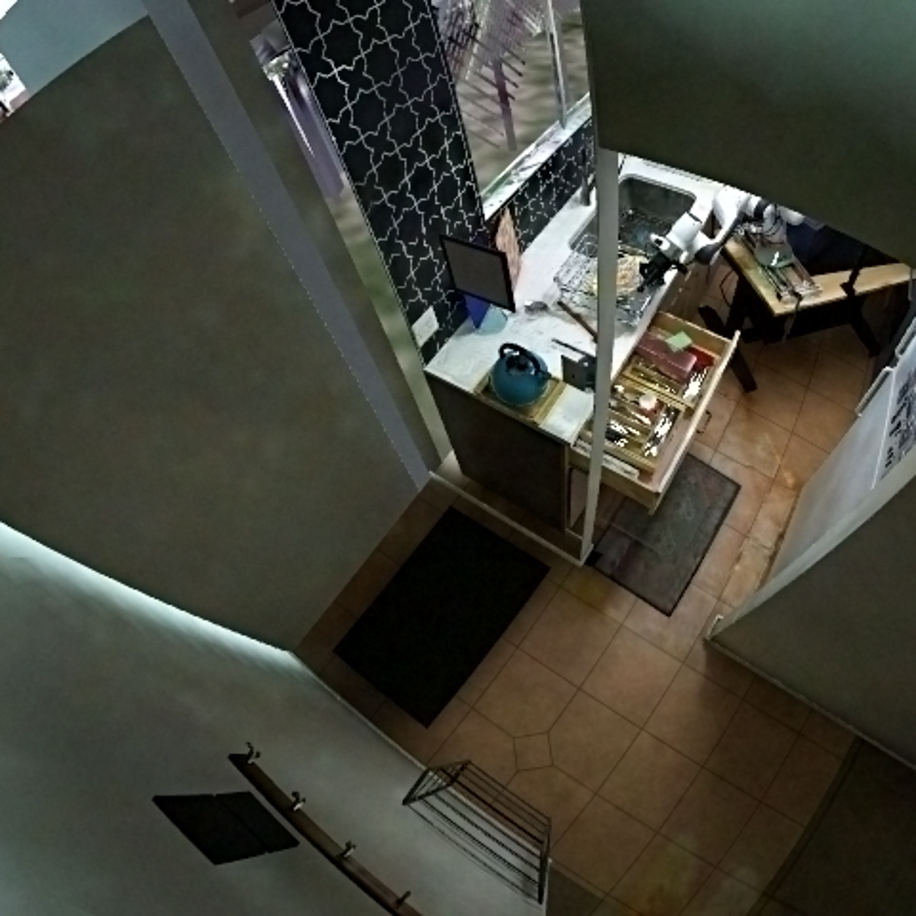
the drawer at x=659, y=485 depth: 1.65 m
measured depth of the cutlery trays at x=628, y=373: 1.99 m
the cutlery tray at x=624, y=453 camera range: 1.85 m
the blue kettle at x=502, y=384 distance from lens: 1.80 m
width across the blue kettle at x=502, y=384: 0.20 m
